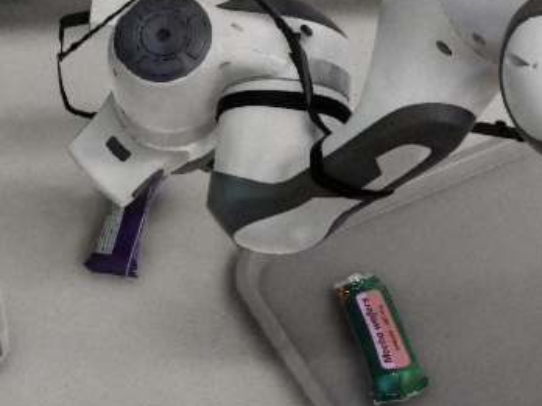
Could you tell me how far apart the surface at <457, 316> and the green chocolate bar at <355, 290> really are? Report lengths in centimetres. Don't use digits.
nine centimetres

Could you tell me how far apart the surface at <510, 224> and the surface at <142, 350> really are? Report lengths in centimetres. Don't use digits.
thirty-six centimetres

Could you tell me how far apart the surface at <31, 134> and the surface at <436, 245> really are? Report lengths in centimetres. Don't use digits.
forty centimetres

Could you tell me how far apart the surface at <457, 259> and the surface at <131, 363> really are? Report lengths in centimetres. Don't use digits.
thirty-one centimetres

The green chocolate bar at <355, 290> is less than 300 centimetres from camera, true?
yes

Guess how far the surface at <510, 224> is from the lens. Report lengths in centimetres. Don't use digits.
one hundred sixty-five centimetres

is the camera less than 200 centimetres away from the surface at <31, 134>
yes

